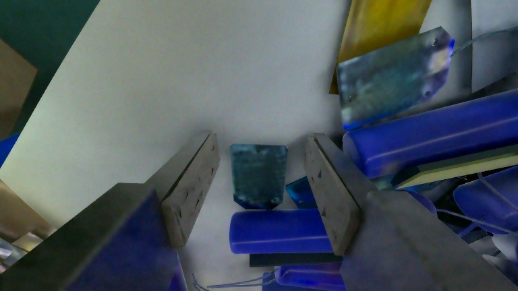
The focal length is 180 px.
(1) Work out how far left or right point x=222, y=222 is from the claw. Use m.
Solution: 0.022 m left, roughly.
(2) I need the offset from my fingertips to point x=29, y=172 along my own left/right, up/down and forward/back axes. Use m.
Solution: Move 0.117 m left, 0.017 m down and 0.006 m forward.
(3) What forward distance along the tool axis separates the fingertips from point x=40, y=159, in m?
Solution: Around 0.005 m to go.
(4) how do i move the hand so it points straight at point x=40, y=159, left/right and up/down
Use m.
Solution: 0.106 m left and 0.010 m down.
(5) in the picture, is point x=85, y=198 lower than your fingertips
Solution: Yes.
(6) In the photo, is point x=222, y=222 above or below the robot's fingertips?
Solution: Point x=222, y=222 appears below the robot's fingertips in the photo.
